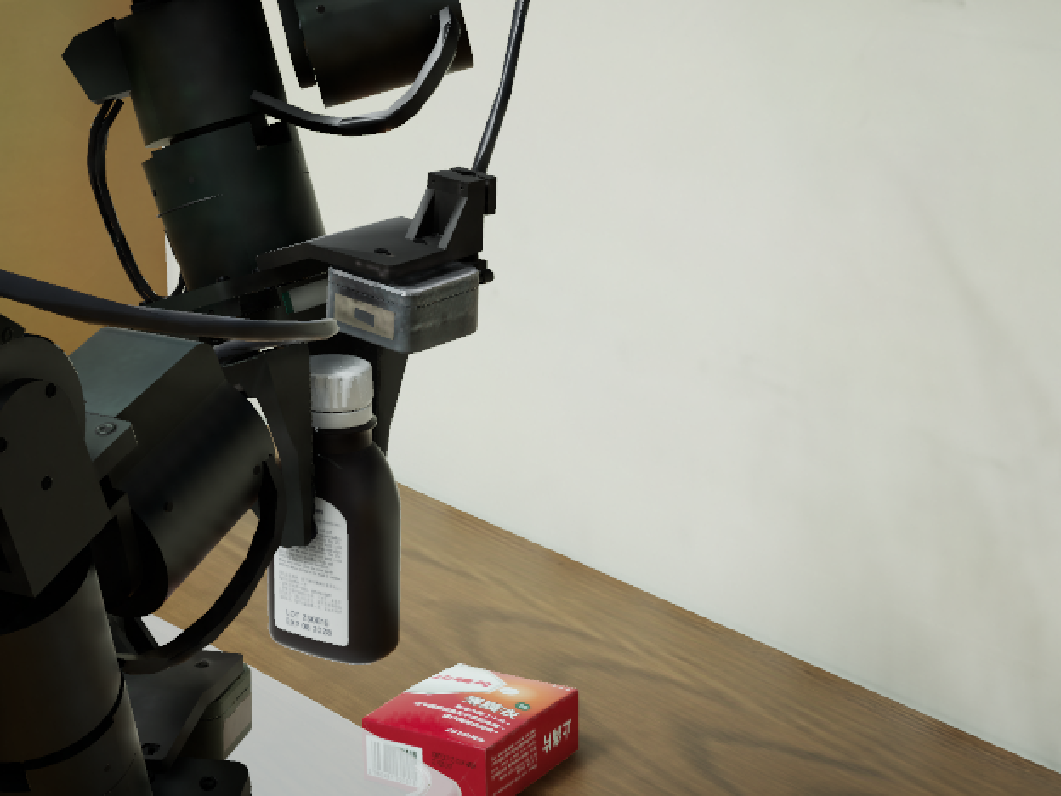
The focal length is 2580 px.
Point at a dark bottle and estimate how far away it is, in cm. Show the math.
Pixel: (361, 558)
Edge pixels: (334, 428), (334, 661)
Span in the image = 661 - 428 = 233 px
Actual span ≈ 8.9 cm
Depth = focal length · actual span / span in the image = 2580 · 8.9 / 233 = 98.5 cm
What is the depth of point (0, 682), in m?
0.71
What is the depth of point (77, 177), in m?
1.81
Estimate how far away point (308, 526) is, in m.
0.95
